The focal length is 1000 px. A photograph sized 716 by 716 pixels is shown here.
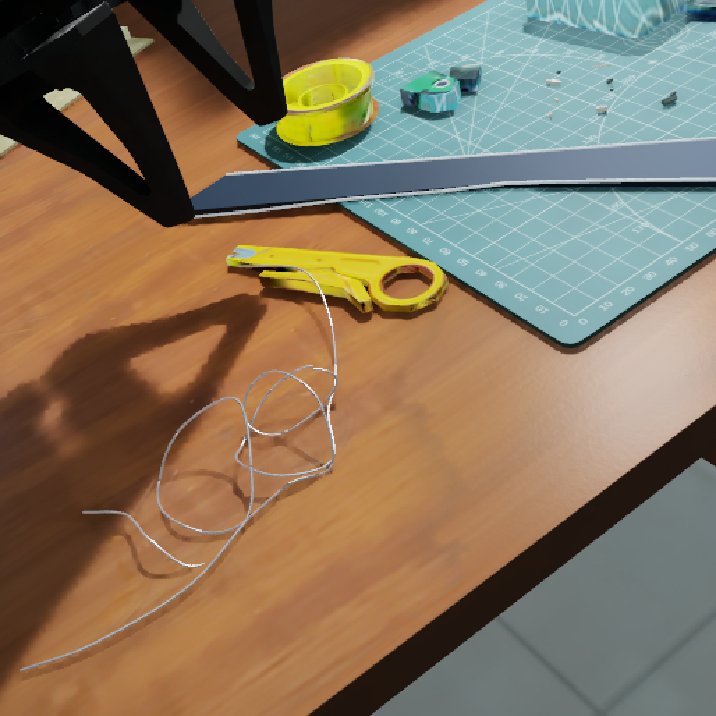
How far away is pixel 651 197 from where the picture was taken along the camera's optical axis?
36.5cm

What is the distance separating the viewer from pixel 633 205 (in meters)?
0.364

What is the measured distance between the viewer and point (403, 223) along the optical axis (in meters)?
0.385

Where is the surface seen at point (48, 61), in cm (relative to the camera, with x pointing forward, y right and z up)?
(27.1, -8.7, 8.3)

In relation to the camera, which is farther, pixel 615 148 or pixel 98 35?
pixel 615 148

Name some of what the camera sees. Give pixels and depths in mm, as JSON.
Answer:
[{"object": "yellow wire stripper", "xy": [326, 266], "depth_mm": 372}, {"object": "yellow spool", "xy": [314, 99], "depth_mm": 463}]

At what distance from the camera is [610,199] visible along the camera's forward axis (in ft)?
1.211

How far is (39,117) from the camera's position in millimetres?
311

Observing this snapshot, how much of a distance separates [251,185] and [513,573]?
220 millimetres

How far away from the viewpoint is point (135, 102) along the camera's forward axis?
289mm

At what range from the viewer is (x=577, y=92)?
1.410ft

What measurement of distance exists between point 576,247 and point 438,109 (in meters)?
0.121

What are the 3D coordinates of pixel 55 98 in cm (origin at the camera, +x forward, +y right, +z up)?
(54.3, -16.9, 14.5)

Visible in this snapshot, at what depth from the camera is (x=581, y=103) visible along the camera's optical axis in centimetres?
42.3

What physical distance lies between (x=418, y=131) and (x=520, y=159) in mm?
56

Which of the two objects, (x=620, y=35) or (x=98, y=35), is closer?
(x=98, y=35)

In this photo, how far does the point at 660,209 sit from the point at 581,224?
2.8 centimetres

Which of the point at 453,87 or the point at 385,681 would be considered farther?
the point at 453,87
